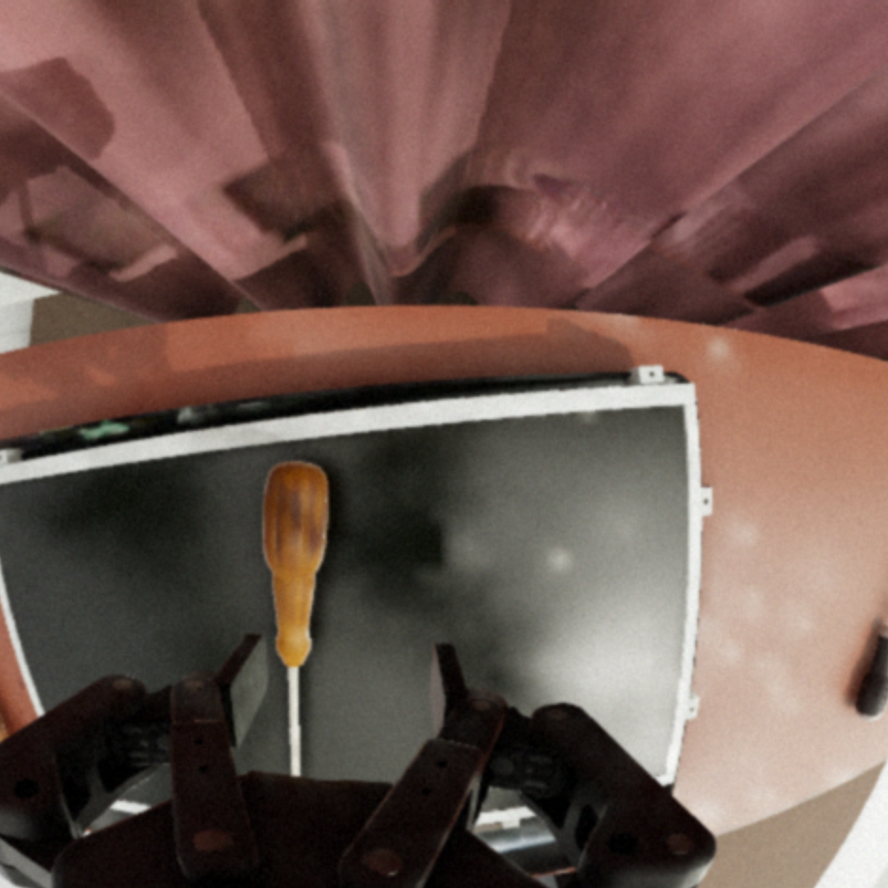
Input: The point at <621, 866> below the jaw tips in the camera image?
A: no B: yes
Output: B
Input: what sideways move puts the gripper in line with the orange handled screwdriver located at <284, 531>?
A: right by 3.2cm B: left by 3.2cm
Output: B
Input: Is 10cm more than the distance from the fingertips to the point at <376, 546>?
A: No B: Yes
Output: B
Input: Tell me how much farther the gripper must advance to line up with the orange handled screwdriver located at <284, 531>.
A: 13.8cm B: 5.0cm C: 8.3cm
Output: B
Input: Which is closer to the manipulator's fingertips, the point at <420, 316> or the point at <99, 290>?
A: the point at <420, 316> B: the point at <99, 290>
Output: A
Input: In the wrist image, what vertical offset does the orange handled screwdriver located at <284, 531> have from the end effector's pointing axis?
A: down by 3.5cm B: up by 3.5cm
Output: B
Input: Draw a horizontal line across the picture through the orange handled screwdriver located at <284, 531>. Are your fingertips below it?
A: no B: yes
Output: B
